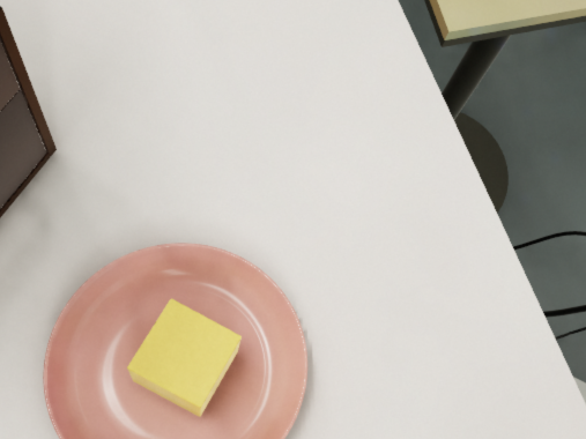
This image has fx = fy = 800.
From the camera, how far is the yellow cube seen at (190, 349) (millimeters)?
roughly 592 millimeters
If you stretched a string from the yellow cube seen at (190, 349) straight to point (505, 185), how long would it be (millimeters)?
roughly 1114 millimeters
Can you measure point (398, 64) to point (37, 22) (millimeters)?
roughly 331 millimeters
i need the depth for point (94, 377)
I need it in millimeters.
roughly 640 millimeters
So how far is point (94, 377) from point (67, 229) (millimeters)?
roughly 126 millimeters
Estimate depth: point (505, 185). I need it in millimeters.
roughly 1573 millimeters
what is distance of point (67, 229) to the camera
I need it in millimeters.
roughly 682 millimeters
